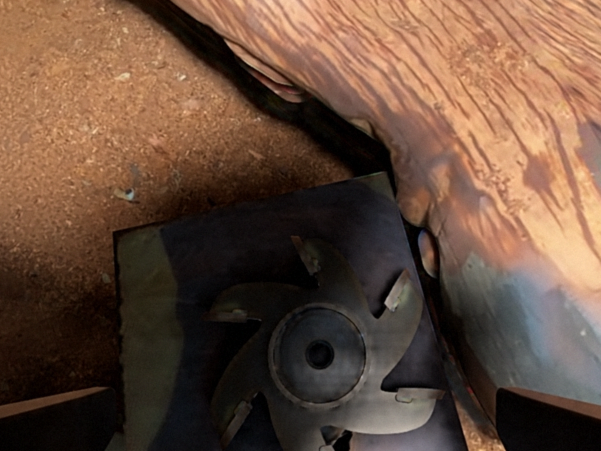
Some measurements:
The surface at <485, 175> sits 22.8cm from the camera.
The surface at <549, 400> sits 7.4cm from the camera.
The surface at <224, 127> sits 42.2cm from the camera.
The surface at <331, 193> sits 15.8cm from the camera.
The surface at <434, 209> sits 23.7cm from the camera.
